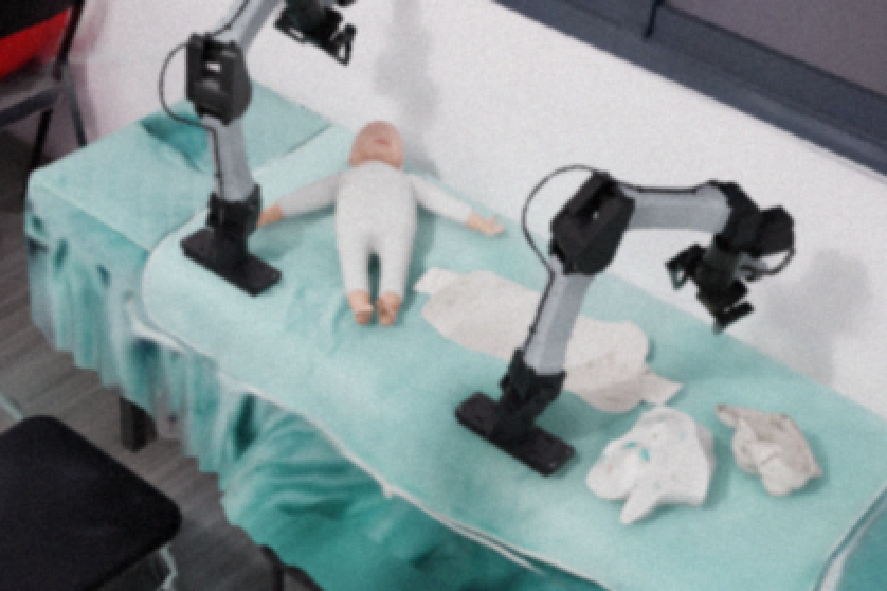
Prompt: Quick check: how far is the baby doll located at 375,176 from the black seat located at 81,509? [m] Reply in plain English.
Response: The 3D distance between the baby doll located at 375,176 and the black seat located at 81,509 comes to 0.81 m.

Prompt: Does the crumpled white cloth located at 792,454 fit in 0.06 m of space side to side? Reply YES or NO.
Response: NO

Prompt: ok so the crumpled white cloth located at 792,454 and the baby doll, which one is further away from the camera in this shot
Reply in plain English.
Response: Of the crumpled white cloth located at 792,454 and the baby doll, the camera is farther from the baby doll.

